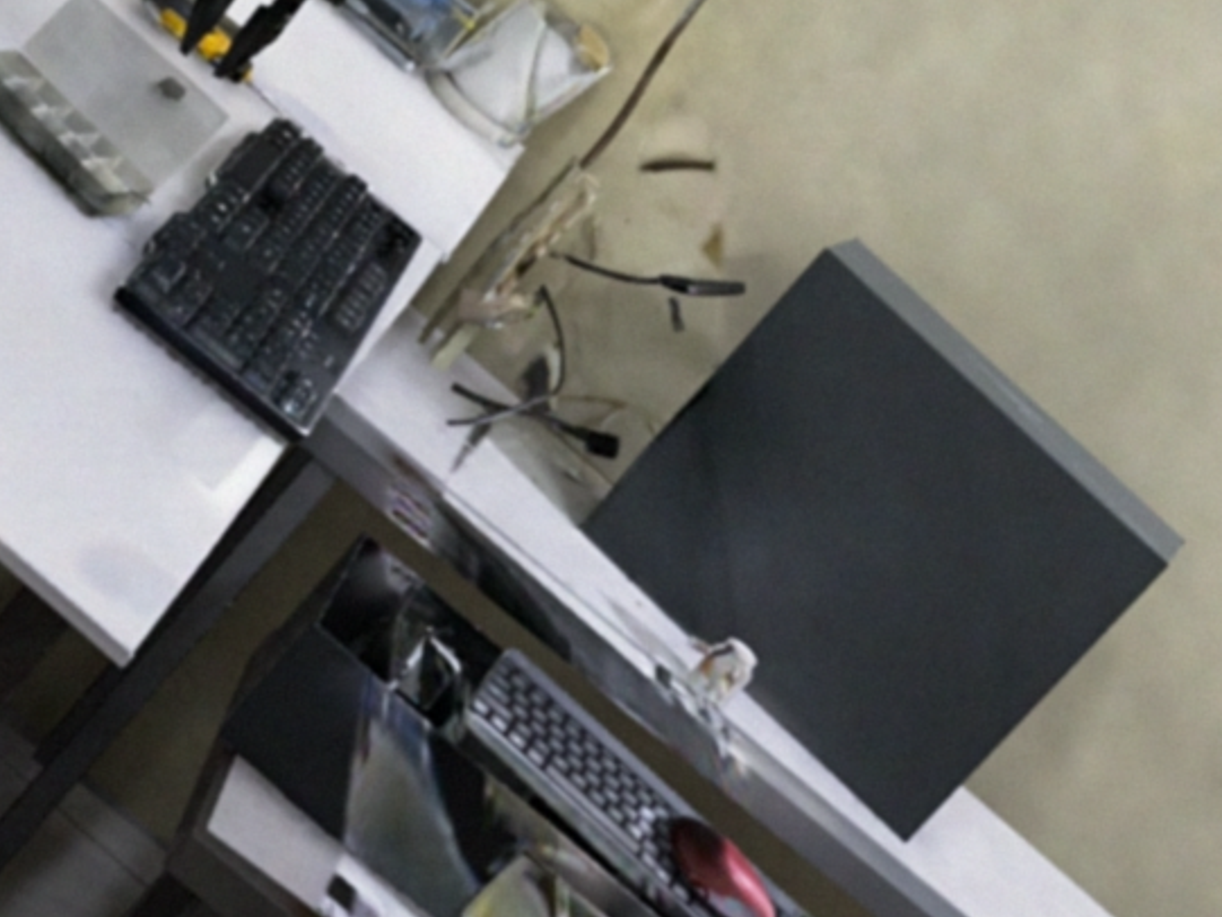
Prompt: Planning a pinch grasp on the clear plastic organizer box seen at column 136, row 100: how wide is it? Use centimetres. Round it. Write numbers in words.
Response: Twelve centimetres.

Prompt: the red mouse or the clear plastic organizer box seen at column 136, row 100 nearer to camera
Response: The clear plastic organizer box.

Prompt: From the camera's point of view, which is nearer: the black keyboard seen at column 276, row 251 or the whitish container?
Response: The black keyboard.

